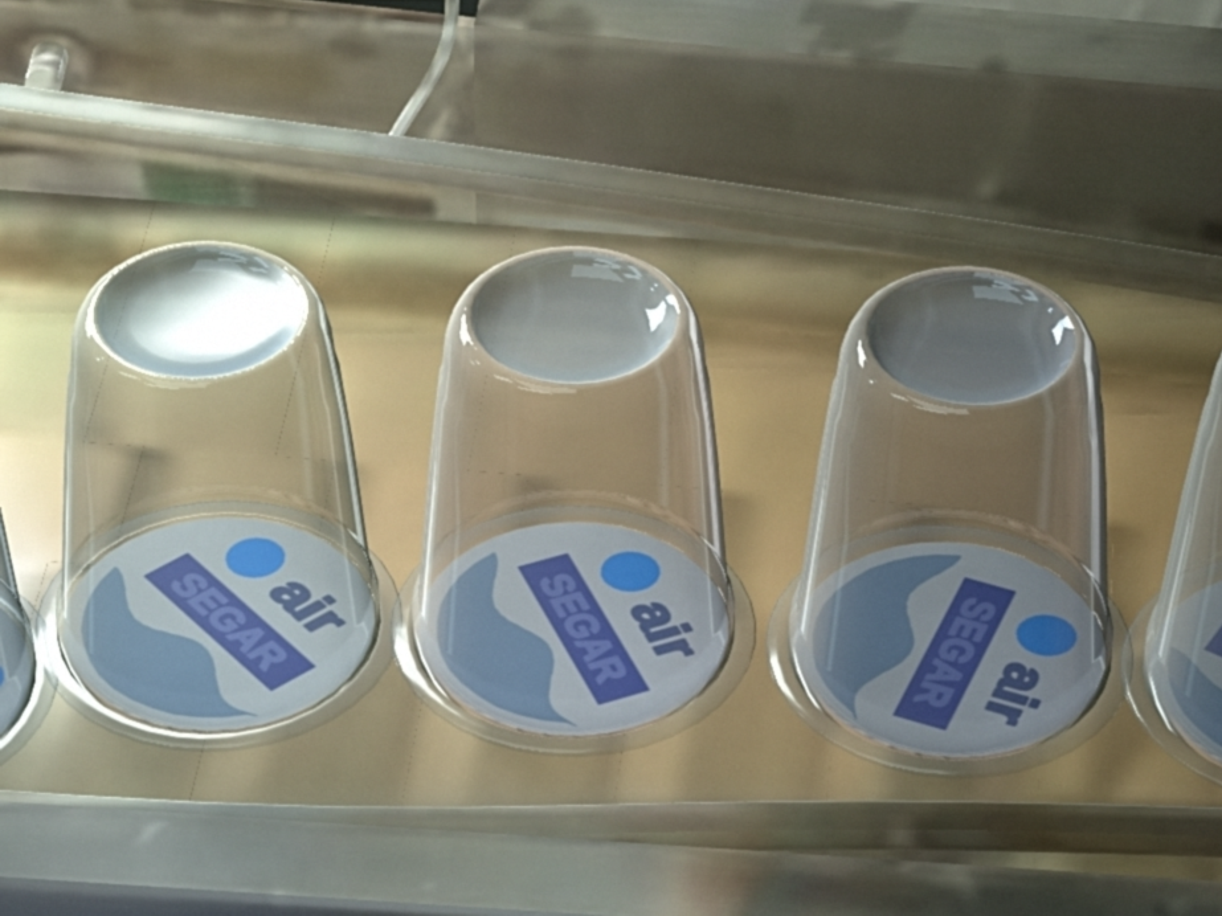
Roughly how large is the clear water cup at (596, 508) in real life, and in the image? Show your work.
True size ≈ 10.1 cm
Edges: (551, 755), (642, 260)
Apparent size = √((642 - 551)² + (755 - 260)²) = 503 px
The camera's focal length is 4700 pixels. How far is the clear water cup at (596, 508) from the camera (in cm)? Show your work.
Depth = focal length × true size / apparent size = 4700 × 10.1 / 503 = 94.4 cm
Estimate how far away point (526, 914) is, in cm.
87.4
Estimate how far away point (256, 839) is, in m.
0.89
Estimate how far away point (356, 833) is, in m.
0.89
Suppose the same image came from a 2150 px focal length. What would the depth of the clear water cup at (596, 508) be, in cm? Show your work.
Depth = focal length × true size / apparent size = 2150 × 10.1 / 503 = 43.2 cm
